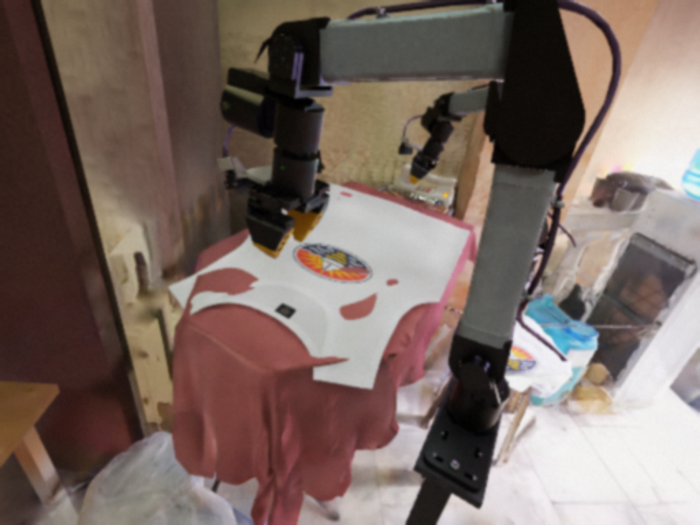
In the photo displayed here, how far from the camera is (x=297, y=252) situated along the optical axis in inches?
31.83

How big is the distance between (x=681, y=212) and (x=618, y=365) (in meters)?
0.676

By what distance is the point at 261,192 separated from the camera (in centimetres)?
45.4

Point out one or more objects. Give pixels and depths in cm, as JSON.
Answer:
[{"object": "white shirt", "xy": [412, 260], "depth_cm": 86.9}]

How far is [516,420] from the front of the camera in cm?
125.0

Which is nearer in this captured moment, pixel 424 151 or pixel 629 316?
pixel 424 151

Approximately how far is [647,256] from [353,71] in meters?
1.626

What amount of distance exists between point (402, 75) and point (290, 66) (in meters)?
0.114

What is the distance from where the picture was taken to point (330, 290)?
714 millimetres

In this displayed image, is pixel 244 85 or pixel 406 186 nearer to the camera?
pixel 244 85

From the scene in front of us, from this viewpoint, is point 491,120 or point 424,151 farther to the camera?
point 424,151

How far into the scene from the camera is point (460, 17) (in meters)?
0.300

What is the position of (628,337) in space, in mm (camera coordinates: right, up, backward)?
(1177, -315, -1517)

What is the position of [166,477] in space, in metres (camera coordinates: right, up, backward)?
(-0.432, -0.505, -0.841)

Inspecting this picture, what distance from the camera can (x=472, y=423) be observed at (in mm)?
453

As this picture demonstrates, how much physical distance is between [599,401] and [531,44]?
1.740 metres

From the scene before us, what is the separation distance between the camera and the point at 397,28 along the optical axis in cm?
32.6

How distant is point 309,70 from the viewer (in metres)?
0.368
